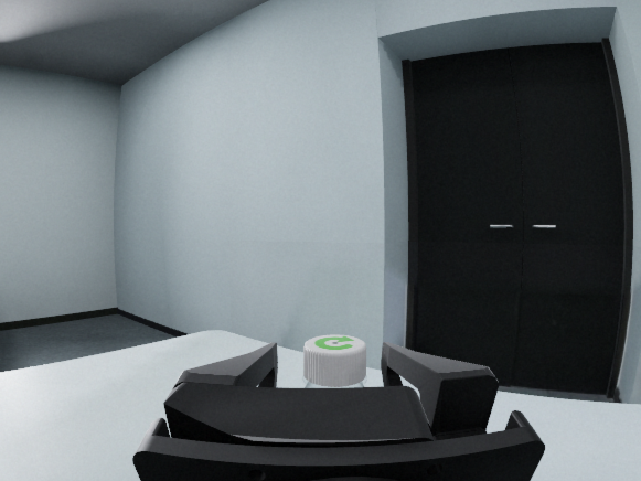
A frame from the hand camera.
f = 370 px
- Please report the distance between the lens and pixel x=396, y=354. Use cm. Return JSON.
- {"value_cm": 14.4}
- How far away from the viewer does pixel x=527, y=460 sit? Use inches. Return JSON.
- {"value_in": 2.8}
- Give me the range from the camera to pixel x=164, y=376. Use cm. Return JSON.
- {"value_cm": 63.2}
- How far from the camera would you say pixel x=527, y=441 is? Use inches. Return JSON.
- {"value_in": 2.7}
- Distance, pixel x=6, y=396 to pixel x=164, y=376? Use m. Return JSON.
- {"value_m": 0.320}
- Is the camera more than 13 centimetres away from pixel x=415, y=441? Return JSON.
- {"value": false}
